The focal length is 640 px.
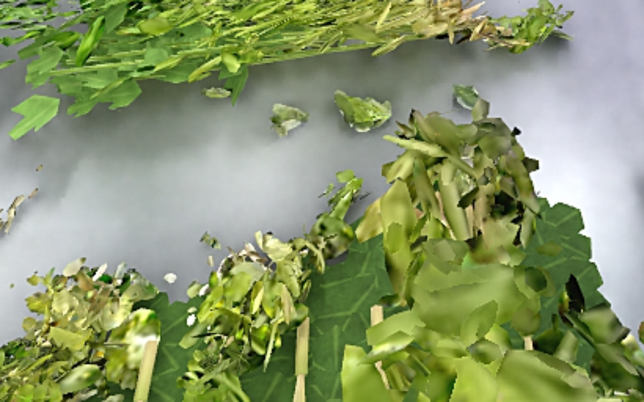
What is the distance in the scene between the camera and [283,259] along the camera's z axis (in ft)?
0.95

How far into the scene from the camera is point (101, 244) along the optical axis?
35.6 cm

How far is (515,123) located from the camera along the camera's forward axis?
342 millimetres

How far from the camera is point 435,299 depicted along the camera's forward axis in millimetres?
167

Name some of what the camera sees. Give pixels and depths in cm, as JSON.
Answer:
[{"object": "cilantro plant", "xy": [490, 277], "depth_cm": 16.1}]

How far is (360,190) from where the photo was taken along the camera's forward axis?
1.080 ft

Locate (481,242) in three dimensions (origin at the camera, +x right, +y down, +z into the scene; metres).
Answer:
(0.044, 0.012, 0.171)

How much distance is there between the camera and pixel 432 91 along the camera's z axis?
14.55 inches

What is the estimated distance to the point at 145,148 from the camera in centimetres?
38.9

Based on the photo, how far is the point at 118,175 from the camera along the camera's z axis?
0.38 meters
